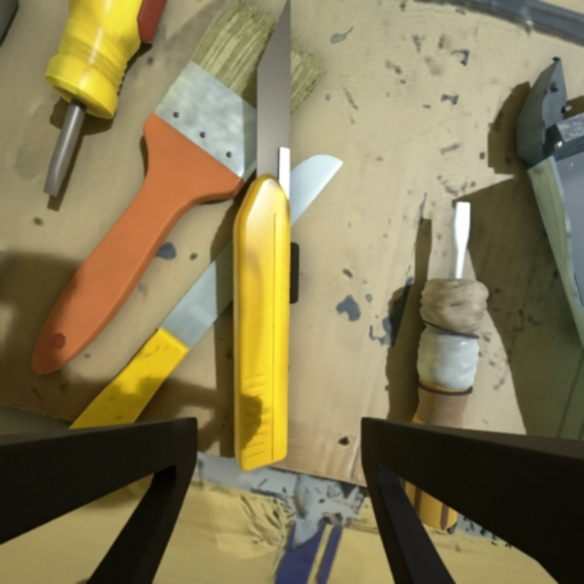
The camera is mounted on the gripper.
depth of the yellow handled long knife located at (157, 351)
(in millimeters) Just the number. 135
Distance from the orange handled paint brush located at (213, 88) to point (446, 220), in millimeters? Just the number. 139
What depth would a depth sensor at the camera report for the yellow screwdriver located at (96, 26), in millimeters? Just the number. 116
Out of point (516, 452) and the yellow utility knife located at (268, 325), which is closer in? point (516, 452)
